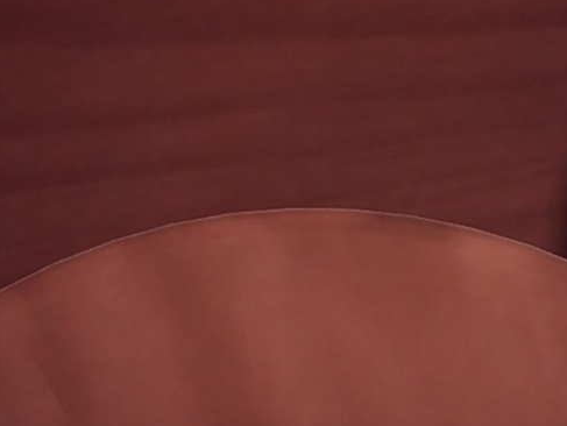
Along the camera's viewing axis, the spot at (454, 109) is 8 inches out.
Measured from the camera, the spot at (430, 329) is 4 inches away.
The spot at (179, 100) lies at roughly 8 inches from the camera.
As far as I can tell, the spot at (136, 253) is 4 inches from the camera.
Measured from the camera, the closer of the spot at (384, 107) and the spot at (390, 399) is the spot at (390, 399).
As far as I can tell, the spot at (48, 139) is 8 inches from the camera.
